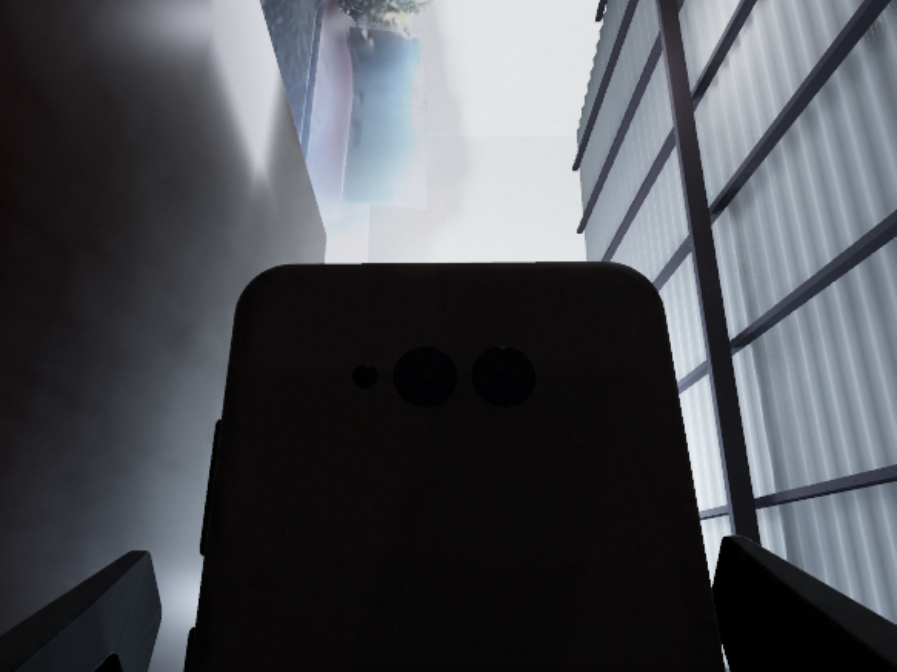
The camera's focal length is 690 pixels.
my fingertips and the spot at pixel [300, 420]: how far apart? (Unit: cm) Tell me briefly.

Looks like 3.2 centimeters.

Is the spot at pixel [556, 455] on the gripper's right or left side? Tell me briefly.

Confirmed: right.

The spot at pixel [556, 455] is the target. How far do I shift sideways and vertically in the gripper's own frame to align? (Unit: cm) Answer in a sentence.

It's 1.9 centimeters to the right and 1.8 centimeters up in the gripper's frame.

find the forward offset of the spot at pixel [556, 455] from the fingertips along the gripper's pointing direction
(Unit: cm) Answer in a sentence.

That'd be 0.7 centimeters.

